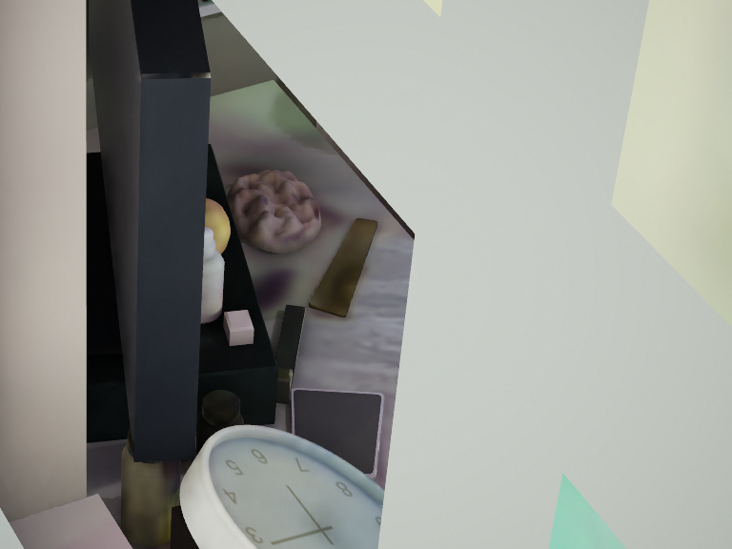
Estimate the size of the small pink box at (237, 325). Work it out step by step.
Physical size ≈ 4.0 cm
Edge pixels: (236, 310), (240, 344)
Apparent size = √((240 − 236)² + (344 − 310)²) = 34 px
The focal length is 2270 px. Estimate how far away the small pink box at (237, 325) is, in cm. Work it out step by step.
Depth = focal length × physical size ÷ apparent size = 2270 × 4.0 ÷ 34 = 267.1 cm
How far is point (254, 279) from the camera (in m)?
2.850
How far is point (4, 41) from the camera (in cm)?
196.4
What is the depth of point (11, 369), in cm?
220.7
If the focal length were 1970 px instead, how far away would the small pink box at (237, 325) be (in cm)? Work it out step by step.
Depth = focal length × physical size ÷ apparent size = 1970 × 4.0 ÷ 34 = 231.8 cm
